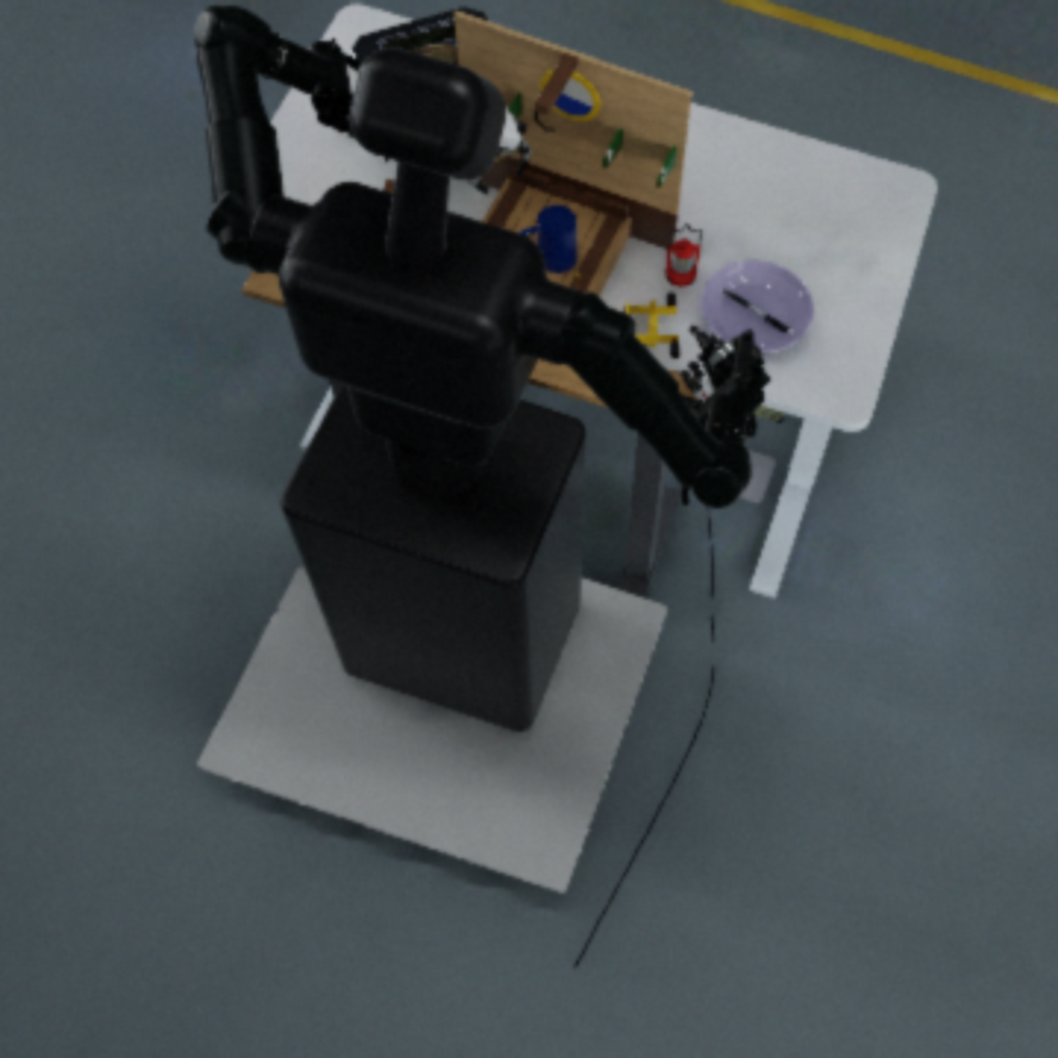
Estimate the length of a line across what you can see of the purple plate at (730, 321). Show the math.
True size ≈ 19.4 cm
Opposite edges: (705, 288), (811, 320)
Size in the image = √((811 - 705)² + (320 - 288)²) = 111 px
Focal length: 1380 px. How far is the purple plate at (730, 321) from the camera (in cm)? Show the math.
Distance from the camera = focal length · true size / size in the image = 1380 · 19.4 / 111 = 241.2 cm
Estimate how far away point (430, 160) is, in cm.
152.4
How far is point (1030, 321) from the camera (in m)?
3.376
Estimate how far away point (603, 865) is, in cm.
266.9
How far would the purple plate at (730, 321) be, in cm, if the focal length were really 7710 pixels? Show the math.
Distance from the camera = focal length · true size / size in the image = 7710 · 19.4 / 111 = 1347.5 cm
